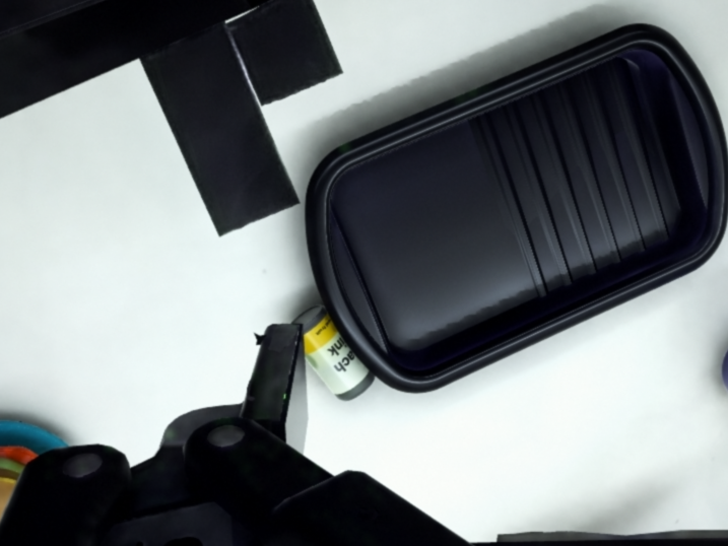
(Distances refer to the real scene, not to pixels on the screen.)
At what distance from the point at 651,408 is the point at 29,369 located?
0.39m

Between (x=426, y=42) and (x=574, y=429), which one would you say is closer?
(x=426, y=42)

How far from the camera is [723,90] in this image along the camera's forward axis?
0.53 meters

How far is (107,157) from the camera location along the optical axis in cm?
46.0

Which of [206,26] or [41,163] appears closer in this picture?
[41,163]

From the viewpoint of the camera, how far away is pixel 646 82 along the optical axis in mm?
509

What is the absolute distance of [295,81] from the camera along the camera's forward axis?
1.548ft

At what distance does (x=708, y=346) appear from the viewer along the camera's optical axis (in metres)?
0.56

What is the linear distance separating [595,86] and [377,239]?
0.16 m

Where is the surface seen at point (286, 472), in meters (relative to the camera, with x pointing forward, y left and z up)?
(0.107, 0.010, -0.025)

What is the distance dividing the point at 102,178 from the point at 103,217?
0.86 inches

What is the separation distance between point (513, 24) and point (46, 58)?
2.718 feet

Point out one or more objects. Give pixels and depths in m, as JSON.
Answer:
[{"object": "black baking tray", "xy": [598, 196], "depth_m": 0.518}]

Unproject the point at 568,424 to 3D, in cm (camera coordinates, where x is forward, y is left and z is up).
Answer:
(55.0, -13.3, -9.9)

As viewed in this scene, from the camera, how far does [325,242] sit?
46.0 centimetres

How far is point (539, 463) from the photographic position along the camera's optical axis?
1.809 feet

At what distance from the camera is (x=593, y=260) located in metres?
0.53
